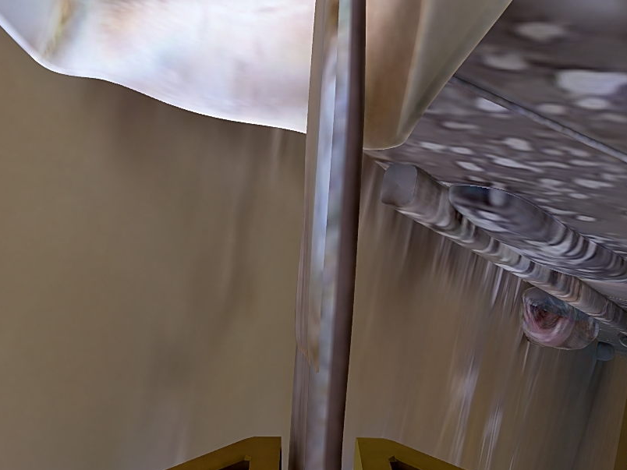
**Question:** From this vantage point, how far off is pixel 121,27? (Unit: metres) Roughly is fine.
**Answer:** Roughly 0.20 m

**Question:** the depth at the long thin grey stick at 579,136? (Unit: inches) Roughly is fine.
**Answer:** Roughly 14 in

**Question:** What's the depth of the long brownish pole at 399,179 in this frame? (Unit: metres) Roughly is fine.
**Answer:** Roughly 0.50 m

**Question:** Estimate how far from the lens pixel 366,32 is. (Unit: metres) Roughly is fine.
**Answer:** Roughly 0.20 m

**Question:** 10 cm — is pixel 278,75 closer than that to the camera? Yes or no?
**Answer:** No

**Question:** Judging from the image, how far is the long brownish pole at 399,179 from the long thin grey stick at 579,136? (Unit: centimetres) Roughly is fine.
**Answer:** Roughly 17 cm

